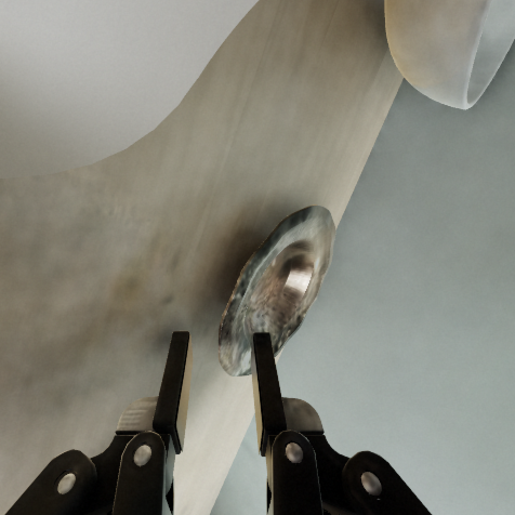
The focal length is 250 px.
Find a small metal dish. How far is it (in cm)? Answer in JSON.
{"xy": [259, 303], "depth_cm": 15.9}
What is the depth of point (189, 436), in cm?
16.7
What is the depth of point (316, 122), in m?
0.131
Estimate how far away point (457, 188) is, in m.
0.169
